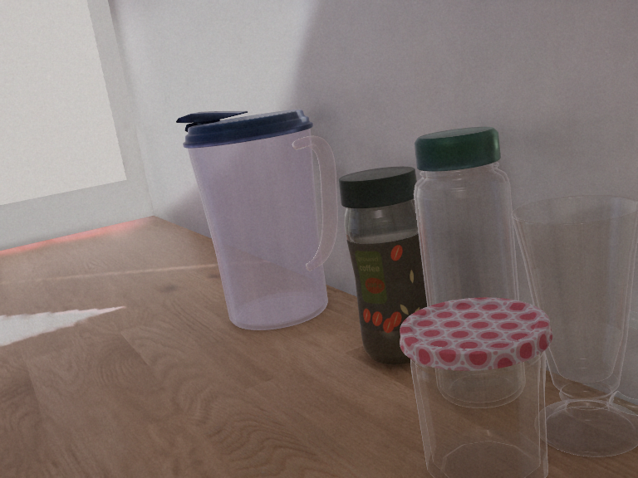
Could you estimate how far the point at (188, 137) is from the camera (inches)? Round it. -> 26in.
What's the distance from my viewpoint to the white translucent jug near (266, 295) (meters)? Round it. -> 0.67m.
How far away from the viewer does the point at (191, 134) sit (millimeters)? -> 657mm.
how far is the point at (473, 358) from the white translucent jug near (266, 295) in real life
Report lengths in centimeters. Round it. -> 36cm.
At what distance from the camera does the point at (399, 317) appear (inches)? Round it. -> 21in.
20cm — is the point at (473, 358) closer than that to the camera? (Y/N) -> N.
